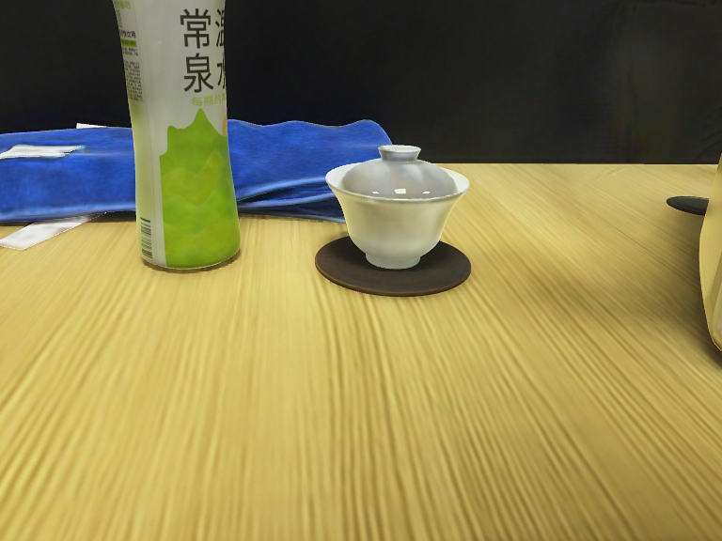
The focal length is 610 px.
[INFO] the white teacup located at <384, 224> camera distance: 0.354 m.
[INFO] dist the white teacup located at <384, 224> to the dark brown round coaster located at <336, 266>: 0.048 m.
[INFO] distance camera to the point at <582, 228>: 0.476 m.
